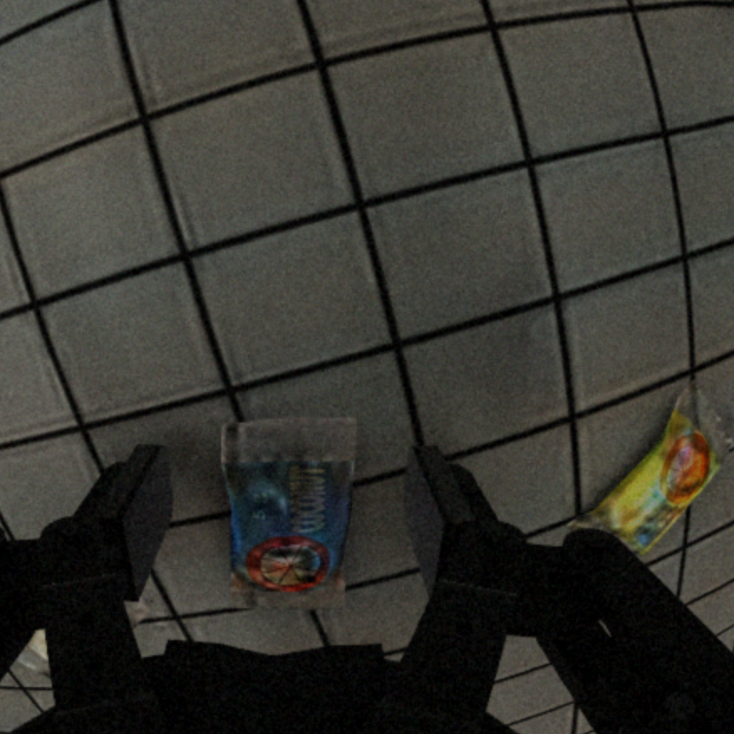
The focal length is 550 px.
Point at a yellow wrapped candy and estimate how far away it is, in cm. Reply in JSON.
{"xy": [640, 527], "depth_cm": 15.4}
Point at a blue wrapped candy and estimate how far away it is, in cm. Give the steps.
Pixel: (270, 547)
Opposite edges: (231, 513), (350, 513)
Span in the image = 350 − 231 = 119 px
Actual span ≈ 3.5 cm
Depth = focal length × actual span ÷ span in the image = 550 × 3.5 ÷ 119 = 16.2 cm
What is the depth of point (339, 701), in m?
0.058
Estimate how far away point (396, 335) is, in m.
0.146
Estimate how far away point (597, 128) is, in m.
0.132
